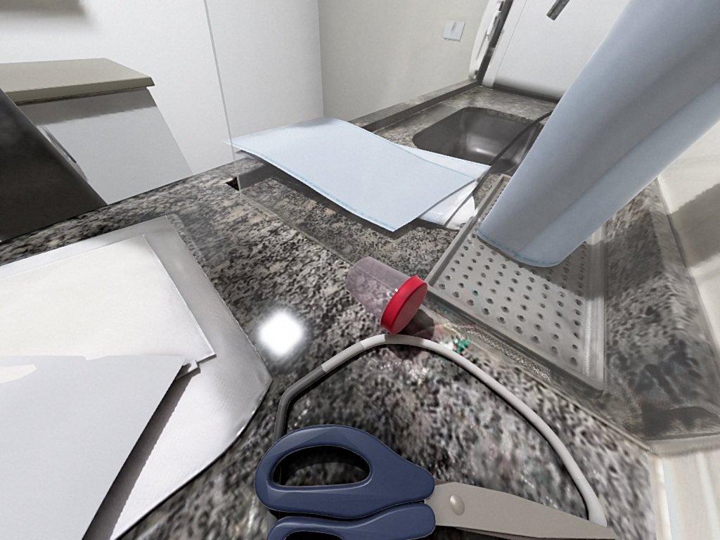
1. Find the distance between the white power cord at x=593, y=510 and the camera.
12.9 cm
2. How far back from the lens is point x=615, y=469?
15.0 cm
3. For this image, determine the depth of point x=70, y=338.
16.3 cm
4. does the blue handled scissors at x=457, y=505 exceed 5 cm in distance from the camera
(yes/no)
yes
5. what is distance between the white power cord at x=593, y=510 and the small clear cup at x=370, y=278
19.2 cm
6. How far is point x=334, y=325 located from the blue handled scissors at x=457, y=505?
13.6 cm
